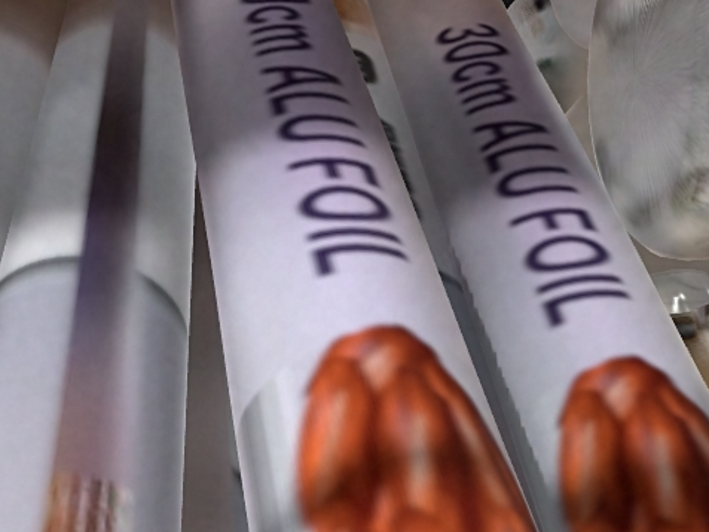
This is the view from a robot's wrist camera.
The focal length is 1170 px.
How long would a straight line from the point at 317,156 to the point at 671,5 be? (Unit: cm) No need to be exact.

~8cm

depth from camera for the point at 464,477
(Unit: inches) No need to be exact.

That's 5in.

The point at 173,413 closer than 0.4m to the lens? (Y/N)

Y

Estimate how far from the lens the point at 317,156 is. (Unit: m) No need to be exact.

It's roughly 0.19m from the lens.

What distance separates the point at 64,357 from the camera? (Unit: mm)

Roughly 192mm.

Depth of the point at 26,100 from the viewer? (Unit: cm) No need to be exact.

I'd estimate 27cm.

